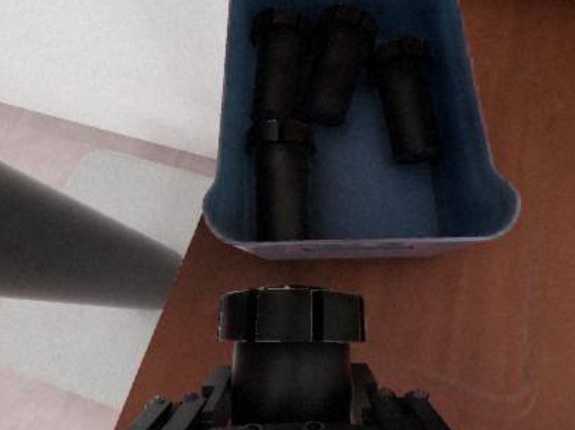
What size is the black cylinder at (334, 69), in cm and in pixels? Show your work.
Actual size ≈ 8.5 cm
Endpoints: (318, 124), (348, 25)
Size in the image = √((348 - 318)² + (124 - 25)²) = 103 px
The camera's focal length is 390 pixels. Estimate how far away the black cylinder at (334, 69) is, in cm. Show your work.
Distance from the camera = focal length × actual size / size in the image = 390 × 8.5 / 103 = 32.2 cm
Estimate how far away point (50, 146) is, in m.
1.208
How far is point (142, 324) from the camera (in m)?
0.764
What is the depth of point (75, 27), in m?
0.709
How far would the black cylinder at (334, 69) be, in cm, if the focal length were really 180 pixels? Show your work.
Distance from the camera = focal length × actual size / size in the image = 180 × 8.5 / 103 = 14.9 cm
